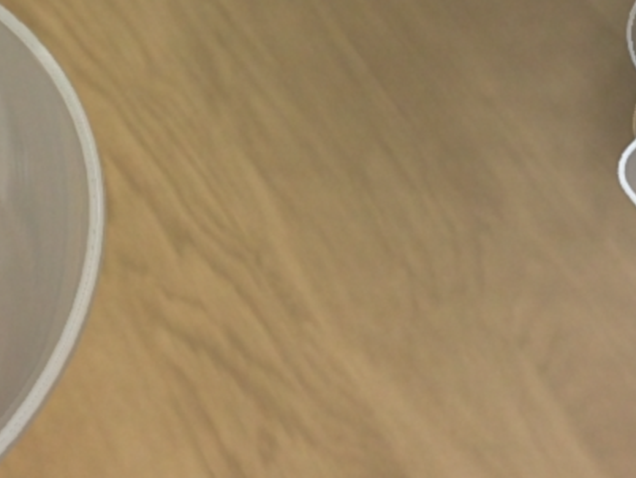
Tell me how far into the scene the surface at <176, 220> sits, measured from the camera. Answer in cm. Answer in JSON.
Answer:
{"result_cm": 32.5}
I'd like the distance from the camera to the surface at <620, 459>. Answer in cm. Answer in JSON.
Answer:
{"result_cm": 29.7}
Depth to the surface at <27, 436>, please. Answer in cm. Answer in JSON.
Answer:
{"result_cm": 29.0}
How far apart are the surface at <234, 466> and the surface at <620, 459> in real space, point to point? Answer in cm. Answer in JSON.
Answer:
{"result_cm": 11.0}
